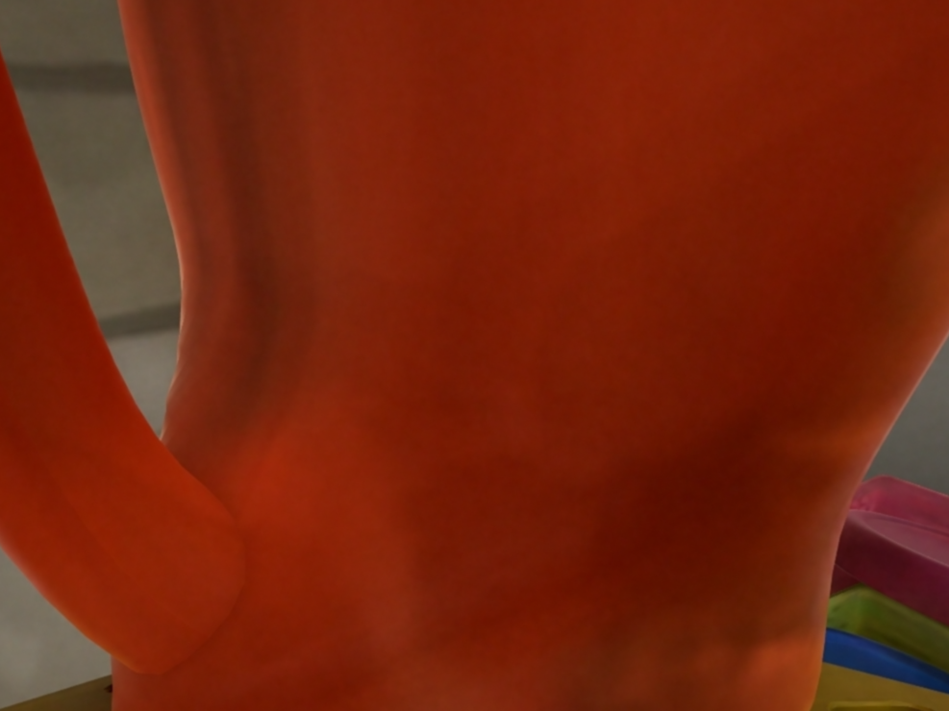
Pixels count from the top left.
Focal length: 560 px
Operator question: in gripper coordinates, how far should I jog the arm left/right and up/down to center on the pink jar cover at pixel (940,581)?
14.9 centimeters right, 3.9 centimeters down.
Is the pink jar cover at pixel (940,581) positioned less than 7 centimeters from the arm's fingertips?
No.
